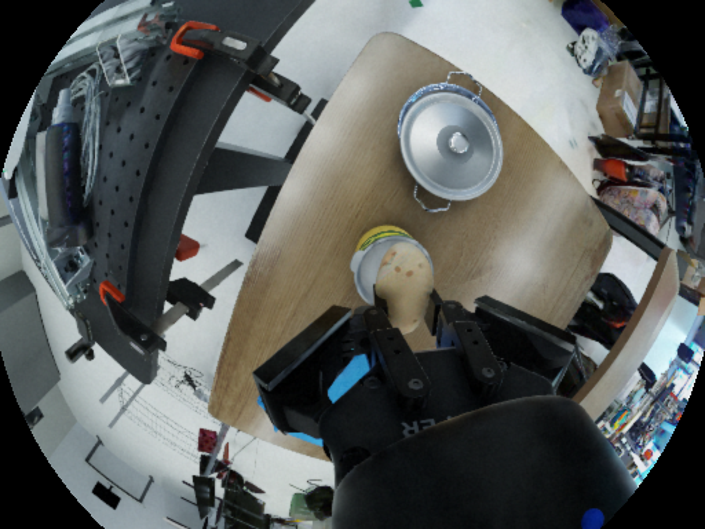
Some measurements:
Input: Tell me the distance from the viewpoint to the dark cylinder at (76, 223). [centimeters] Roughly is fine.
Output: ~13cm
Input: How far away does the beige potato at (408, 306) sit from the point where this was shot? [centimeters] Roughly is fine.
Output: ~14cm
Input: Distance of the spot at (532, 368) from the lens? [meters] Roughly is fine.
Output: ~0.08m
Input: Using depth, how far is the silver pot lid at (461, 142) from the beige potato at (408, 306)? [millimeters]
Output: ~141mm
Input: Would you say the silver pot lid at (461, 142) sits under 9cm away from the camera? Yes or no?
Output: No
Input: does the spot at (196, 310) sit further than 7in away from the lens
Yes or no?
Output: Yes
